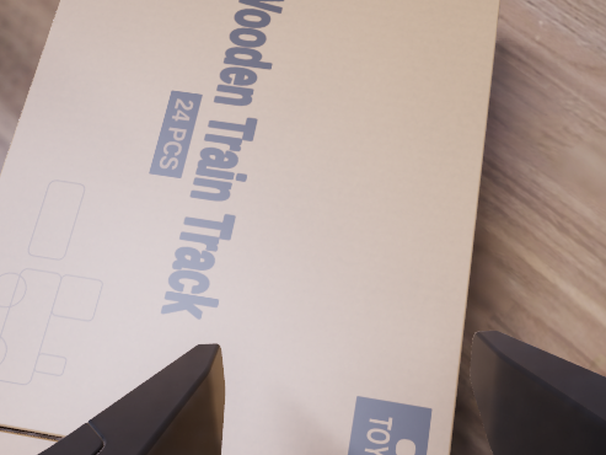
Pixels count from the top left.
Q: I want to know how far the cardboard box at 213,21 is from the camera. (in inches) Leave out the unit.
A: 8.2
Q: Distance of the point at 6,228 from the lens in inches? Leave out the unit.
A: 7.2
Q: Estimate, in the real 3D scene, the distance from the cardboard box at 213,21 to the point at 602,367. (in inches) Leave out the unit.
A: 7.2
